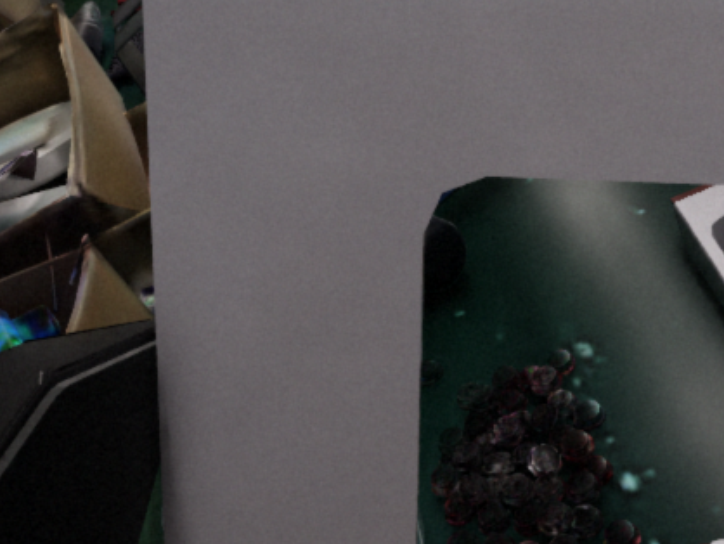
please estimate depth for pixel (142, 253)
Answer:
about 0.464 metres
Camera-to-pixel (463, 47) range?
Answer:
about 0.087 metres
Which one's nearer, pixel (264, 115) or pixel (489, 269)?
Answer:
pixel (264, 115)
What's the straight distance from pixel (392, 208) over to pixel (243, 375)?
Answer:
about 0.021 metres
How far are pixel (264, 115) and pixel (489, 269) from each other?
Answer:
about 0.301 metres
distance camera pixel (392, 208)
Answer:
about 0.092 metres
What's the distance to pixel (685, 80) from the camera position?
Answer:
about 0.085 metres
